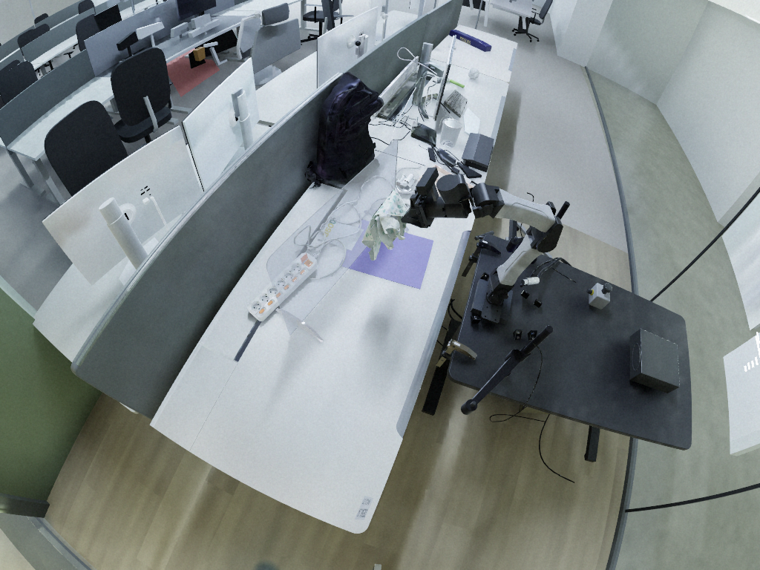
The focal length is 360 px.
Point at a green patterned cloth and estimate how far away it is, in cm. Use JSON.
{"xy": [384, 217], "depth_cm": 96.3}
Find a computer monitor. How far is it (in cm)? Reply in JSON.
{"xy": [444, 74], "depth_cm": 165.6}
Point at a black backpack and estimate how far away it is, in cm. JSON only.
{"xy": [336, 119], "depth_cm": 135.4}
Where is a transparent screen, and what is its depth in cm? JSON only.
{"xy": [346, 221], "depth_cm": 117.9}
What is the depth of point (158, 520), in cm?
130.8
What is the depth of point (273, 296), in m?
1.233
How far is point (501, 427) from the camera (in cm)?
178.9
